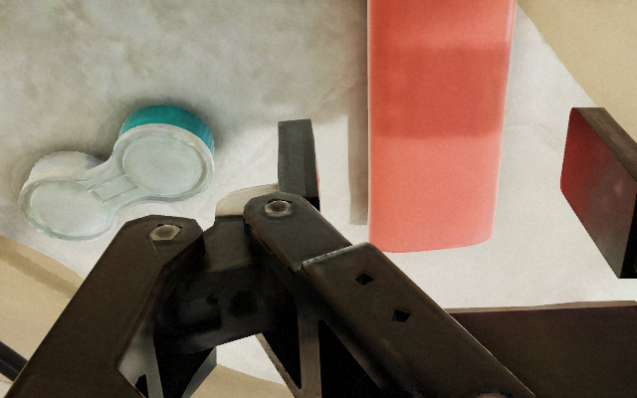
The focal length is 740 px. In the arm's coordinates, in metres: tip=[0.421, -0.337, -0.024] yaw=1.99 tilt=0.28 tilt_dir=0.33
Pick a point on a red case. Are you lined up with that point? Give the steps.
Red case: pixel (452, 131)
Going straight down, the gripper lands at: (420, 73)
Gap right in the image ≈ 0.010 m
Gap up in the image ≈ -0.020 m
Image right, in the arm's axes = (cos(yaw), sin(yaw)) = (cos(1.99), sin(1.99)) = (-0.407, 0.913)
Image up, in the arm's axes = (-sin(yaw), cos(yaw)) = (-0.913, -0.407)
Move = gap right × image right + gap up × image up = 0.010 × (-0.407, 0.913) + (-0.020) × (-0.913, -0.407) = (0.014, 0.017) m
New position = tip + move = (0.421, -0.337) + (0.014, 0.017) = (0.435, -0.320) m
Distance to move = √(0.014² + 0.017²) = 0.022 m
Lined up (within 0.02 m)? 0.022 ≥ 0.02, so no
